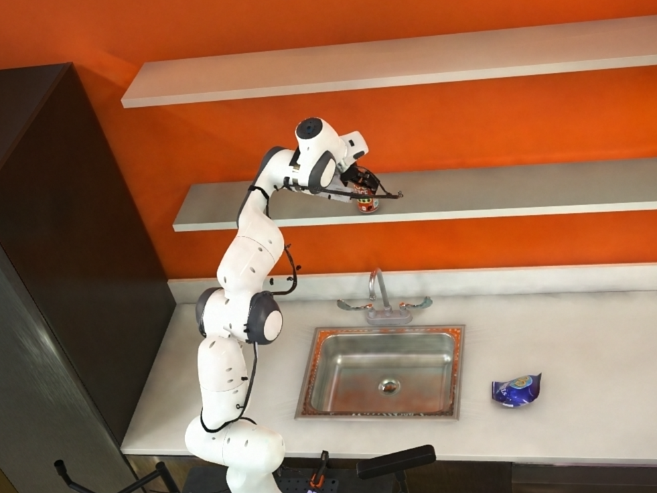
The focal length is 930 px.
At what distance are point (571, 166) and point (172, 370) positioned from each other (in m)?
1.39

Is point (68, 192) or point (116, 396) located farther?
point (116, 396)

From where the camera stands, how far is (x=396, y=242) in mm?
2877

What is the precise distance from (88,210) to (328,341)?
33.35 inches

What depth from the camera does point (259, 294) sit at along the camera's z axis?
209.1cm

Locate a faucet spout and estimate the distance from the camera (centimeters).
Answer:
(376,270), 278.4 centimeters

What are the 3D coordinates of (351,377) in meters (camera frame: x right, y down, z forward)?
(0.073, 0.416, 2.956)

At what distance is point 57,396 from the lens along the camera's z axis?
8.579 feet

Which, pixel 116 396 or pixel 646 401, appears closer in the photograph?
pixel 646 401

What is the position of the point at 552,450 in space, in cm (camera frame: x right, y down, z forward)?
(59.6, 54.2, 248.1)

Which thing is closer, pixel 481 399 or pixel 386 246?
pixel 481 399

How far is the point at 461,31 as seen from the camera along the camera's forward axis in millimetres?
2347

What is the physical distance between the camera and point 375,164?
268.3cm

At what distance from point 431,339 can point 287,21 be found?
1084 mm

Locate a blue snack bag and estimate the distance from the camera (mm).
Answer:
(500, 391), 2591 mm

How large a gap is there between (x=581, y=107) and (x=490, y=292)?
0.72 m

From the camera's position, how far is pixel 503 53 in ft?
7.32

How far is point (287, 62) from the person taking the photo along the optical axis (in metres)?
2.41

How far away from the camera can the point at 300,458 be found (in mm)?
2666
